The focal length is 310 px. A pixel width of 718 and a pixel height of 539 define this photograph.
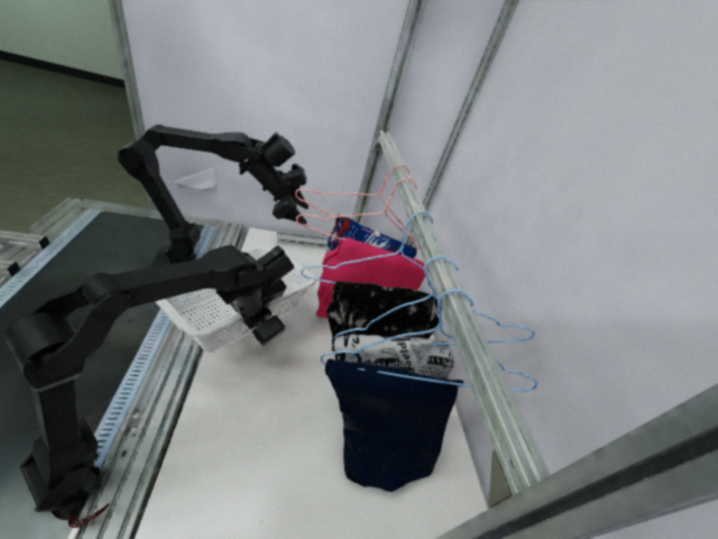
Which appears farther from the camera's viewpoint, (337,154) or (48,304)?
(337,154)

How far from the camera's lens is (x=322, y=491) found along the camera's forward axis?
665mm

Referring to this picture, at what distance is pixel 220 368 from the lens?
2.693ft

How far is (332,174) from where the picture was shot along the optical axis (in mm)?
1208

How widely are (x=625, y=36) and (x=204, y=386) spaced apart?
114.4 cm

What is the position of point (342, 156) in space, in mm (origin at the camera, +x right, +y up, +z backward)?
(-56, 420, -1165)

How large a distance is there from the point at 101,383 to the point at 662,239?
1.119 meters

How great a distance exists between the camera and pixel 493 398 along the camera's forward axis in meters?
0.334

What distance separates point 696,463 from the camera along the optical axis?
16.3cm

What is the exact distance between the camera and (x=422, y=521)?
0.661 m

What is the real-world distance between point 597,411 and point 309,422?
601 millimetres

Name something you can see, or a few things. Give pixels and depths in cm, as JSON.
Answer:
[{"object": "dark blue garment", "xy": [393, 428], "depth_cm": 65.9}]

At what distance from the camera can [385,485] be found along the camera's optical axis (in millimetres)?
670

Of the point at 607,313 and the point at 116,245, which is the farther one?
the point at 116,245

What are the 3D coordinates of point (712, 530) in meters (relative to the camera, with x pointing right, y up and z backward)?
(0.437, -0.322, -0.363)

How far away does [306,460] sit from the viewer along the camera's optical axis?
0.702m

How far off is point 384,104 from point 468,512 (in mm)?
1121

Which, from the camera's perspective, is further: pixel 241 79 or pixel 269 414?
pixel 241 79
